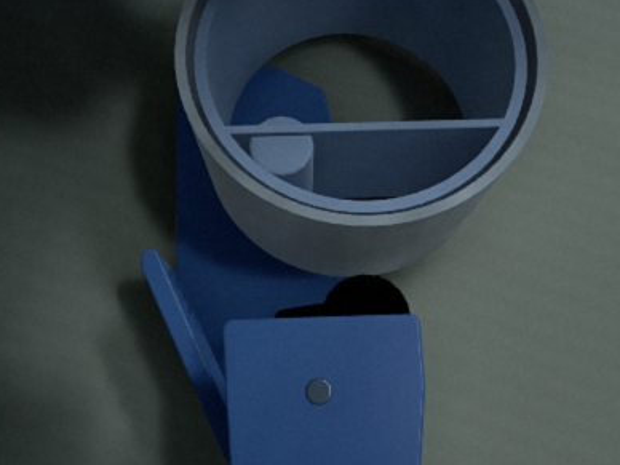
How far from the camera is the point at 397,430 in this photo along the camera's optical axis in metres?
0.121

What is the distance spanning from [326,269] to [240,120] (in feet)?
0.170

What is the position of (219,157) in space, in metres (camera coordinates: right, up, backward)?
(-0.018, 0.015, -0.136)

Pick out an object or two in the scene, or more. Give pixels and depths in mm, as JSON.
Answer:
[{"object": "blue tape dispenser", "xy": [326, 369], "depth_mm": 124}]

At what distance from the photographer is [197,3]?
148 mm

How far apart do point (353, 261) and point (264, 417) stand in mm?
52

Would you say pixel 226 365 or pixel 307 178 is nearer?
pixel 226 365

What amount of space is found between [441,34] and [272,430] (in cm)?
11.6

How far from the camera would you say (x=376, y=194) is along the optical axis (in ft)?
0.596

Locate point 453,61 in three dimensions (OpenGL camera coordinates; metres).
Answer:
(0.040, 0.047, -0.184)

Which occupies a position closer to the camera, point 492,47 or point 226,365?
point 226,365

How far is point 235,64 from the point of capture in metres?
0.178

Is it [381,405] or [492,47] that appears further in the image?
[492,47]

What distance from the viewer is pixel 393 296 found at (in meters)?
0.132

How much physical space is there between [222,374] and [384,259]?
5.1cm

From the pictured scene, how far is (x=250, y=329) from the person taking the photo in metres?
0.126

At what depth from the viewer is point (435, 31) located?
0.181 meters

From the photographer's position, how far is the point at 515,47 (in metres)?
0.147
